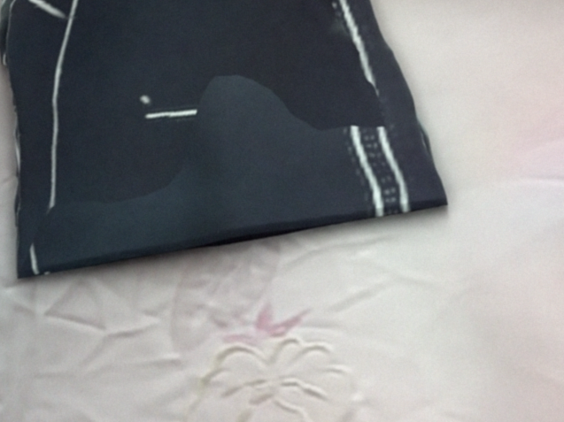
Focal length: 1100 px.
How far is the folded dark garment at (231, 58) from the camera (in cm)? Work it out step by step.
Real span ≈ 27.9 cm
Opposite edges: (11, 95), (382, 34)
Apparent span = √((382 - 11)² + (95 - 34)²) = 376 px
Depth = focal length · real span / apparent span = 1100 · 27.9 / 376 = 81.6 cm
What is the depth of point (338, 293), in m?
0.703
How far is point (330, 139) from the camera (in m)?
0.764
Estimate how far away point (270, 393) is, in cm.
66.7
